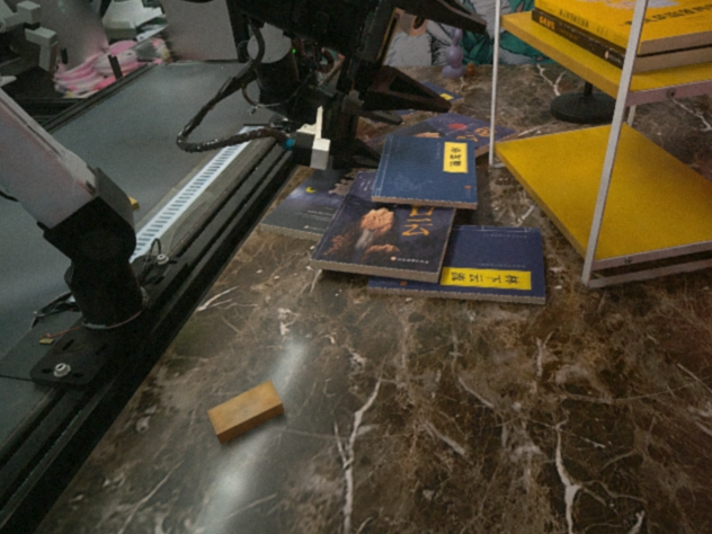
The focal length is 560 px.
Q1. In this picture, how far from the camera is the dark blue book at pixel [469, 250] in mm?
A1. 632

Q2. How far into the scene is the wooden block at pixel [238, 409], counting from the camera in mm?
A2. 475

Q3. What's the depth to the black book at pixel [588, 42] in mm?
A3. 530

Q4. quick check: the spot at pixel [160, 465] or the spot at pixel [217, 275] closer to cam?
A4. spot at pixel [160, 465]

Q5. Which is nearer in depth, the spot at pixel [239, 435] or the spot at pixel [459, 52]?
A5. spot at pixel [239, 435]

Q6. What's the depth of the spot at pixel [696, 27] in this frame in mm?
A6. 477

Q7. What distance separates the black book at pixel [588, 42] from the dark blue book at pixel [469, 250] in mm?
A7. 240

